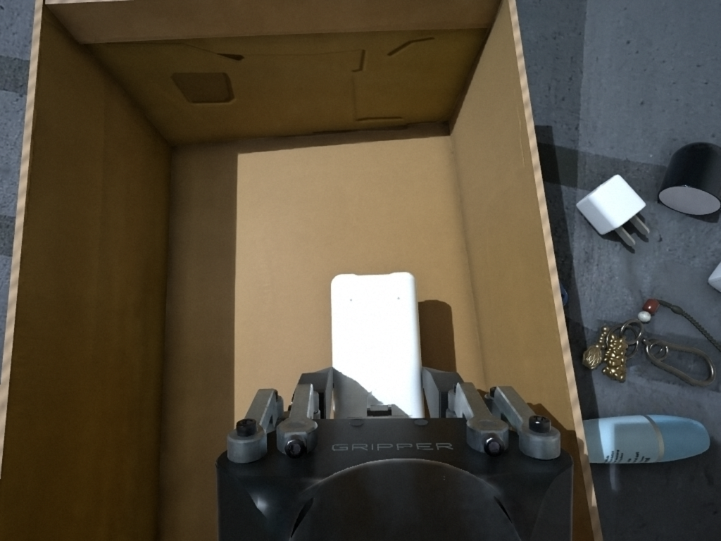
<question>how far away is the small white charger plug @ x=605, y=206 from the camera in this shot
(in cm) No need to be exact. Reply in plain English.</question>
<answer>The photo places the small white charger plug @ x=605, y=206 at a depth of 28 cm.</answer>
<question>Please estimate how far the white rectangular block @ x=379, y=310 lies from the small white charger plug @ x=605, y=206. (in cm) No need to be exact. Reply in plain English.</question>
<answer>The direct distance between the white rectangular block @ x=379, y=310 and the small white charger plug @ x=605, y=206 works out to 17 cm.</answer>
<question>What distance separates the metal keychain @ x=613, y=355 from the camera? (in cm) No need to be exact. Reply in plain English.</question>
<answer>Judging by eye, the metal keychain @ x=613, y=355 is 28 cm from the camera.</answer>
